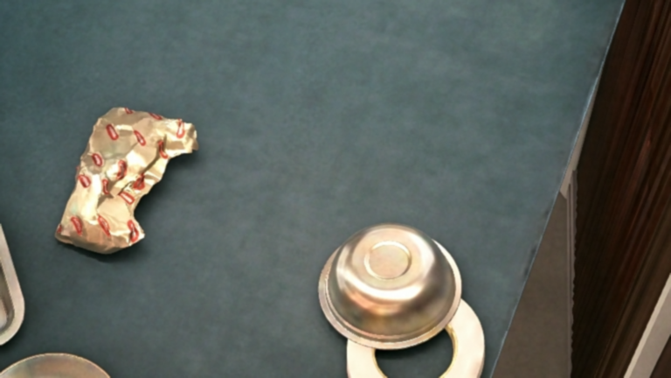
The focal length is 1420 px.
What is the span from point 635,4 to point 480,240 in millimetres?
469

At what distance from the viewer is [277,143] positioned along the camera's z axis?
4.589ft

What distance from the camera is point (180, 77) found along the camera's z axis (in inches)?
56.73

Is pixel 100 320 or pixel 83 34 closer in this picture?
pixel 100 320

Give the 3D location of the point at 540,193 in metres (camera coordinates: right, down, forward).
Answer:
(0.196, 0.005, 1.363)

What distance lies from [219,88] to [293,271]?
221 millimetres

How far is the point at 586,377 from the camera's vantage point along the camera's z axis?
1.797m

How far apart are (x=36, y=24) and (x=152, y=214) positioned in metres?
0.265

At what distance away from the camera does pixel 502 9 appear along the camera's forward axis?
1474mm

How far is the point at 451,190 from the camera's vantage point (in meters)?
1.367

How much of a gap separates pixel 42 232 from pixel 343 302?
306 mm

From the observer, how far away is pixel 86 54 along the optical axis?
1.458m

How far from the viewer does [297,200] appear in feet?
4.480

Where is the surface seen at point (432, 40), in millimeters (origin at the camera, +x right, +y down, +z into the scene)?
(100, -152, 1456)

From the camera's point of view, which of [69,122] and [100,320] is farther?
[69,122]

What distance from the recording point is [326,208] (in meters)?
1.360

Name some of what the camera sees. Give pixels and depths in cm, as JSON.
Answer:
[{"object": "snack package", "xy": [102, 183], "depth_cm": 132.6}, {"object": "silver bowl", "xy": [399, 297], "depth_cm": 125.1}, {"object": "white ring", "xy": [460, 331], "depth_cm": 127.9}]

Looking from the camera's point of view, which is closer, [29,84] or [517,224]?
[517,224]
